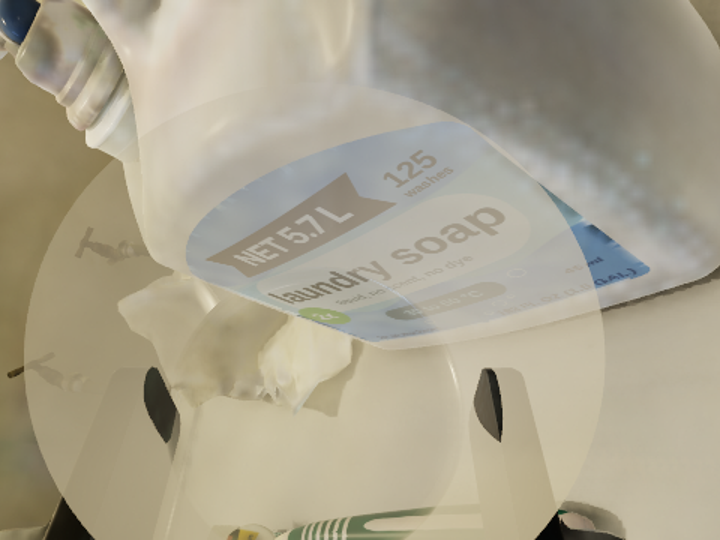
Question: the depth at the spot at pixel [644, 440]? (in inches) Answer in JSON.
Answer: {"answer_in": 9}

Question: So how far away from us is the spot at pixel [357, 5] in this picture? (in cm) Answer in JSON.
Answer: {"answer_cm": 13}

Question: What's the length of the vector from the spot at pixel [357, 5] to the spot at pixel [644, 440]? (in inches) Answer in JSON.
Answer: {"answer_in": 8}

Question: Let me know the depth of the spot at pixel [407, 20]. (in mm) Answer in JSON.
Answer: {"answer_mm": 129}

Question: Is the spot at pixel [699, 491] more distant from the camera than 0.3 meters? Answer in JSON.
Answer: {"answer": false}

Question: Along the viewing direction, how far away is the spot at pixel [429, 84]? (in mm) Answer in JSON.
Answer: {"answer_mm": 138}

